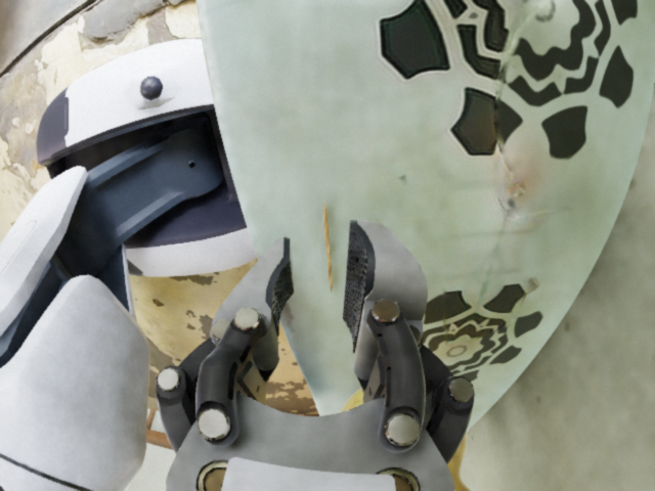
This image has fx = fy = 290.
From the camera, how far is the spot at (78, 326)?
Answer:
17.9 centimetres
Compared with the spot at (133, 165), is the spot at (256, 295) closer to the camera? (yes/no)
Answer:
yes
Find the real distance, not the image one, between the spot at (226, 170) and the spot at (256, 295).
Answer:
66.1 centimetres
